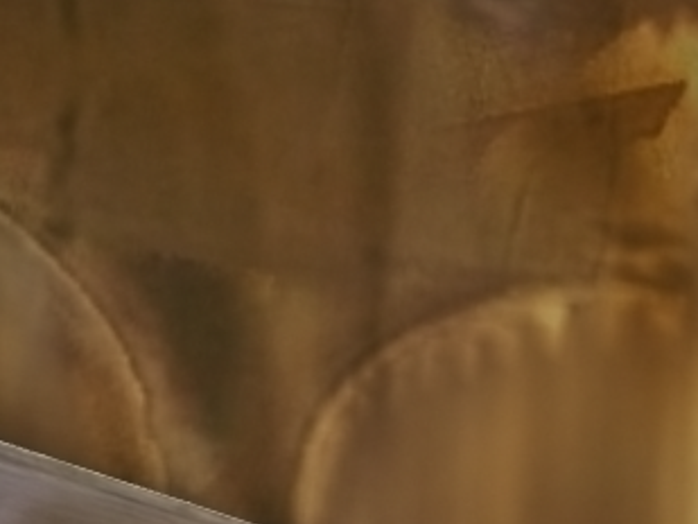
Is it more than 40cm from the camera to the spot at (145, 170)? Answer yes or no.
Yes.

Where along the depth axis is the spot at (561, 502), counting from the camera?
77.8cm.

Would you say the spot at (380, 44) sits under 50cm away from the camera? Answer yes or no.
No.

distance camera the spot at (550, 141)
81.7cm.

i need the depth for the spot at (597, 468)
78.2cm.

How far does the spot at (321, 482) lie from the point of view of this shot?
77.9cm.

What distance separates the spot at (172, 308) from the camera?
79.7cm.

